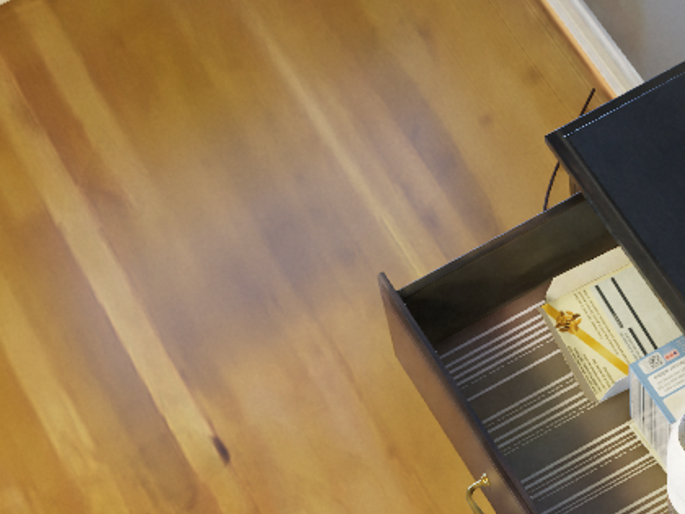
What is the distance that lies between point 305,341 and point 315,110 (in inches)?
18.76

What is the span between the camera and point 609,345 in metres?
2.73

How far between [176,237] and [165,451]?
0.42 m

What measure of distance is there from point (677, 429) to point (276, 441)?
1753 mm

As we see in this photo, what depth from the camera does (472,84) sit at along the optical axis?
13.555ft

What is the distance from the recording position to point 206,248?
4.03 meters

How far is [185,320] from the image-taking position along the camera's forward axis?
3968 millimetres

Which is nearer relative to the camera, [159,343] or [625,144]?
[625,144]

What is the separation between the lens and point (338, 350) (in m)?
3.90

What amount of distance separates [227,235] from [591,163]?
1.50 meters

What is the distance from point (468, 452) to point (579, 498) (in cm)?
14.2

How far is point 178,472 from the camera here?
150.57 inches

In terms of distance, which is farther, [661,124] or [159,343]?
[159,343]

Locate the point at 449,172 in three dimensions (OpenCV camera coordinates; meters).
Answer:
(0.191, -0.151, 4.046)

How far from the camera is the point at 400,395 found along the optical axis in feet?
12.60

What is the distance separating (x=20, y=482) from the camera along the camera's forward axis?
3.85 m

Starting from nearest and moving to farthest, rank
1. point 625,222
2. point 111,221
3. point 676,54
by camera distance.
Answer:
point 625,222, point 676,54, point 111,221

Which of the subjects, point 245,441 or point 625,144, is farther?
point 245,441

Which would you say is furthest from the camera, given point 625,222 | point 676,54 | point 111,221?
point 111,221

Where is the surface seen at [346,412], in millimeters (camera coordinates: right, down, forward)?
(7, 263, 3839)

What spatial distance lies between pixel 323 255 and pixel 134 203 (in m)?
0.37

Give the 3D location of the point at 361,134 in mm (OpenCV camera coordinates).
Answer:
(34, -222, 4110)

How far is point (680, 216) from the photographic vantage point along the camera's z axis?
8.467 ft
